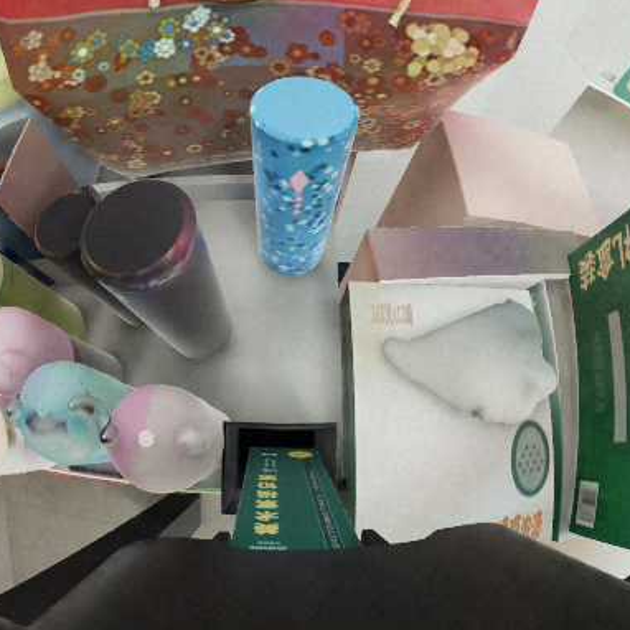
Q1. distance from camera to the dark cylindrical tumbler at (193, 314)? A rough figure will do.
A1. 22 cm.

Q2. distance from camera to the point at (568, 360)? A rough figure will do.
A2. 32 cm.

Q3. distance from camera to the red gift bag at (89, 15)? A rough figure will do.
A3. 15 cm.

Q4. distance from camera to the pale crumpled cloth at (498, 373)? A rough figure will do.
A4. 28 cm.

Q5. distance from camera to the point at (190, 436)? A rough figure will do.
A5. 15 cm.

